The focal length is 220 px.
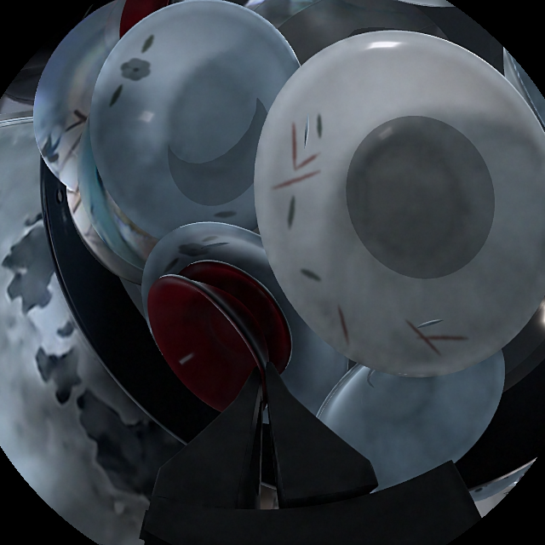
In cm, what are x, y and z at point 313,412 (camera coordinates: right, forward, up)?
(2.6, 11.9, -8.8)

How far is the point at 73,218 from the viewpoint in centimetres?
14.7

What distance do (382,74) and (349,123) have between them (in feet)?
0.103

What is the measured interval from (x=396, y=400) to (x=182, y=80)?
28.7cm

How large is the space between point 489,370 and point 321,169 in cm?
16.9

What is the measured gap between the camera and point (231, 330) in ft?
0.465

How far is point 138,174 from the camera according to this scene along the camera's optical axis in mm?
136

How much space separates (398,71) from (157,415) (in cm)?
30.0

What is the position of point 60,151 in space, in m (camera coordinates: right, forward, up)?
(-0.196, 0.115, 0.112)

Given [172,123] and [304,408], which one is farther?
[172,123]

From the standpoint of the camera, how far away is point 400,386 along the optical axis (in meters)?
0.138

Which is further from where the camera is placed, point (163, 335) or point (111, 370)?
point (111, 370)

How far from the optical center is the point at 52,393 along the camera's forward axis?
0.112 metres

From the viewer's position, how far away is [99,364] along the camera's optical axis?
175 mm

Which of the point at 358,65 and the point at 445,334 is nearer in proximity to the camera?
the point at 358,65

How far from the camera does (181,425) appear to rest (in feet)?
0.538

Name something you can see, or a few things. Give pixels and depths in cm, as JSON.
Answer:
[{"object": "off-white bowl", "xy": [368, 86], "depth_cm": 6.9}]

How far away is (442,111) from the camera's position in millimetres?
69
